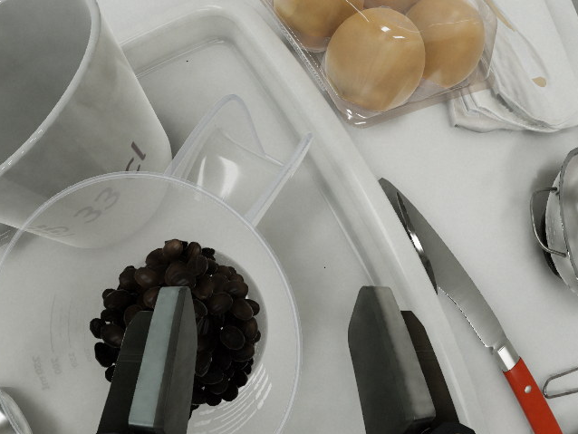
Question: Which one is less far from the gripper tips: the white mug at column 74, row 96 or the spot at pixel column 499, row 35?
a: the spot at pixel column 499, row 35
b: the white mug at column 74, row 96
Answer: b: the white mug at column 74, row 96

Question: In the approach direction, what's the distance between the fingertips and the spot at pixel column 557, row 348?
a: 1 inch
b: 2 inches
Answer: a: 1 inch

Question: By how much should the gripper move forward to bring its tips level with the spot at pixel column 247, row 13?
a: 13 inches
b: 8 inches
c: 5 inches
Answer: c: 5 inches

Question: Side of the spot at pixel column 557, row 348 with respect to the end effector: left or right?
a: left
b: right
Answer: b: right

